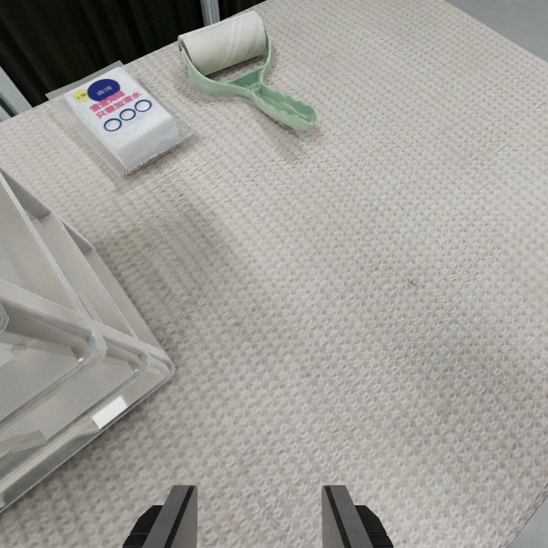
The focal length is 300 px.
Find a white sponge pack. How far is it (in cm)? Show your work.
Pixel: (101, 97)
Edges: (87, 144), (145, 89)
Size in pixels = sqrt((145 - 87)**2 + (144 - 89)**2) = 80 px
Actual size ~ 8.7 cm
Distance = focal length * actual size / size in pixels = 300 * 8.7 / 80 = 32.6 cm
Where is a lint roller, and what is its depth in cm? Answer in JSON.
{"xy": [196, 47], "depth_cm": 34.8}
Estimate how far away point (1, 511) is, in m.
0.215
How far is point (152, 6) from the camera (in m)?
0.620
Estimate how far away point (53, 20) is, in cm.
54.6
